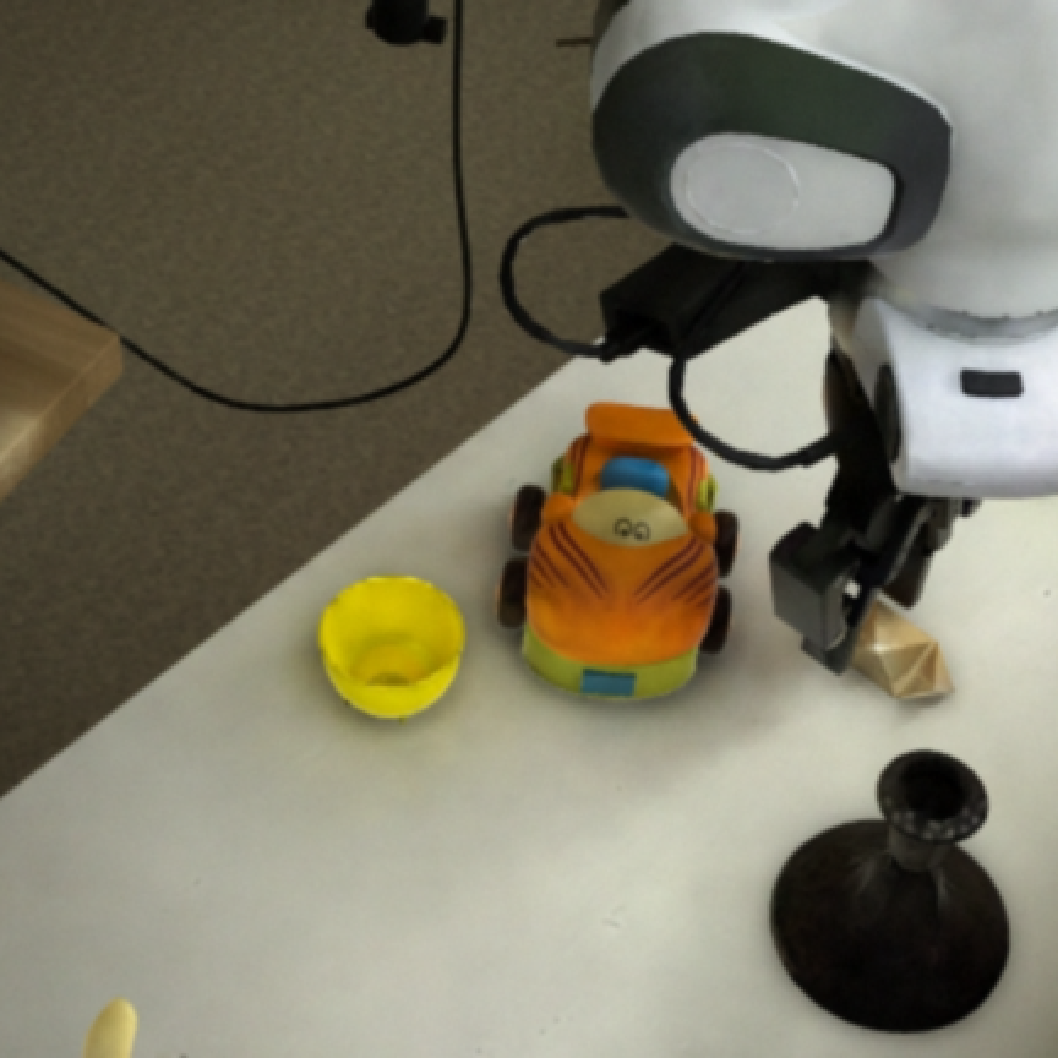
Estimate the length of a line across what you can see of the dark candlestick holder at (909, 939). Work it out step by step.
Actual span ≈ 9.3 cm
Edges: (769, 915), (991, 879)
Apparent span = √((991 - 769)² + (915 - 879)²) = 225 px
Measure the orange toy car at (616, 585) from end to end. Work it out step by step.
Actual span ≈ 12.8 cm
Edges: (603, 697), (639, 406)
Apparent span = √((639 - 603)² + (697 - 406)²) = 293 px
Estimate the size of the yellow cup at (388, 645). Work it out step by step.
Actual span ≈ 5.9 cm
Edges: (319, 622), (457, 668)
Apparent span = √((457 - 319)² + (668 - 622)²) = 145 px
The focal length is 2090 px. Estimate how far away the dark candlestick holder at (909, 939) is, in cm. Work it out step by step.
Distance = focal length · actual span / apparent span = 2090 · 9.3 / 225 = 86.4 cm
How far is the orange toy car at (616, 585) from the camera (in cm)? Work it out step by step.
Distance = focal length · actual span / apparent span = 2090 · 12.8 / 293 = 91.3 cm
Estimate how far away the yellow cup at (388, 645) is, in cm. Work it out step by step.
Distance = focal length · actual span / apparent span = 2090 · 5.9 / 145 = 85.0 cm
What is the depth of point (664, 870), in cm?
83.2
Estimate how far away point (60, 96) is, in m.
2.394
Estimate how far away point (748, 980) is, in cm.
80.5
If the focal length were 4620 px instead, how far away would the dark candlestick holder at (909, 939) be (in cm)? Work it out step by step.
Distance = focal length · actual span / apparent span = 4620 · 9.3 / 225 = 191.0 cm
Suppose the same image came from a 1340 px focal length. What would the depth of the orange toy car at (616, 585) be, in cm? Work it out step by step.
Distance = focal length · actual span / apparent span = 1340 · 12.8 / 293 = 58.5 cm
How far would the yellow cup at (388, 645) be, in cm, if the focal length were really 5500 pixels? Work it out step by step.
Distance = focal length · actual span / apparent span = 5500 · 5.9 / 145 = 223.8 cm
